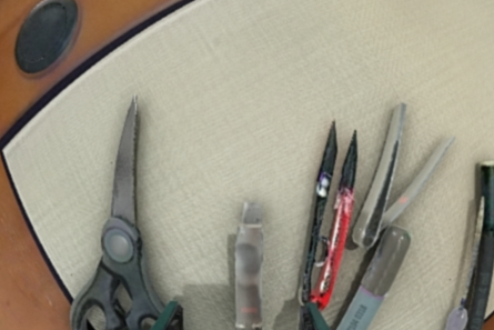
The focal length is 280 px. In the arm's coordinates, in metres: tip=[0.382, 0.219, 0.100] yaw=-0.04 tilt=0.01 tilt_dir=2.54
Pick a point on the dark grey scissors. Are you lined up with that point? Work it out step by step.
Dark grey scissors: pixel (125, 270)
Going straight down, the gripper lands at: (242, 320)
Gap right in the image ≈ -0.064 m
Gap up in the image ≈ 0.021 m
Image right, in the arm's axes = (cos(yaw), sin(yaw)) = (cos(-0.04), sin(-0.04)) = (0.999, -0.040)
Image up, in the arm's axes = (-sin(yaw), cos(yaw)) = (0.040, 0.999)
Move = gap right × image right + gap up × image up = -0.064 × (0.999, -0.040) + 0.021 × (0.040, 0.999) = (-0.063, 0.024) m
Target = tip + move = (0.382, 0.219) + (-0.063, 0.024) = (0.319, 0.243) m
Length of the move = √((-0.063)² + 0.024²) = 0.067 m
Lined up (within 0.02 m)? 0.067 ≥ 0.02, so no
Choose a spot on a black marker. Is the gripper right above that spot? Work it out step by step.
Black marker: pixel (485, 269)
Going straight down, the gripper lands at: (242, 320)
Gap right in the image ≈ 0.164 m
Gap up in the image ≈ 0.012 m
Image right, in the arm's axes = (cos(yaw), sin(yaw)) = (cos(-0.04), sin(-0.04)) = (0.999, -0.040)
Image up, in the arm's axes = (-sin(yaw), cos(yaw)) = (0.040, 0.999)
Move = gap right × image right + gap up × image up = 0.164 × (0.999, -0.040) + 0.012 × (0.040, 0.999) = (0.164, 0.005) m
Target = tip + move = (0.382, 0.219) + (0.164, 0.005) = (0.546, 0.224) m
Length of the move = √(0.164² + 0.005²) = 0.164 m
Lined up (within 0.02 m)? 0.164 ≥ 0.02, so no
